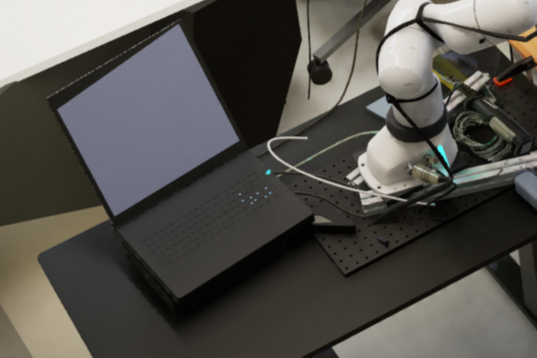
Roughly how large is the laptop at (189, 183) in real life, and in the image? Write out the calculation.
Actual size ~ 54.3 cm
Endpoints: (110, 60), (242, 267)
Size in the image = sqrt((242 - 110)**2 + (267 - 60)**2) = 246 px
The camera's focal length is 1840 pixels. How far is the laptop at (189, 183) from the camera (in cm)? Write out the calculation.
Distance from the camera = focal length * actual size / size in the image = 1840 * 54.3 / 246 = 406.1 cm
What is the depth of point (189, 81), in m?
4.129
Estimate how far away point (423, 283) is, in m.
3.918
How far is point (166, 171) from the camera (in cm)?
411.4
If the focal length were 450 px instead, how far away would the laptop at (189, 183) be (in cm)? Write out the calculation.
Distance from the camera = focal length * actual size / size in the image = 450 * 54.3 / 246 = 99.3 cm
